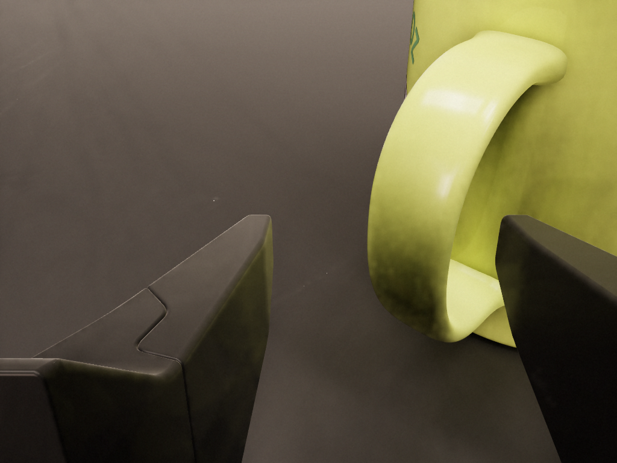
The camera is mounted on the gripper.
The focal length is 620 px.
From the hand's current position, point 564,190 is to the right.
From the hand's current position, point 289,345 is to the left.
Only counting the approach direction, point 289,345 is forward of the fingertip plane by 3 cm.
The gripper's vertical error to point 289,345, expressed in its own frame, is 5 cm down.
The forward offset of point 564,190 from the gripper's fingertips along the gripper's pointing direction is 2 cm.
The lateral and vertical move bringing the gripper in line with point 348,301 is 0 cm left and 5 cm down.
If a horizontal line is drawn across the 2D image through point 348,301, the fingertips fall above it.
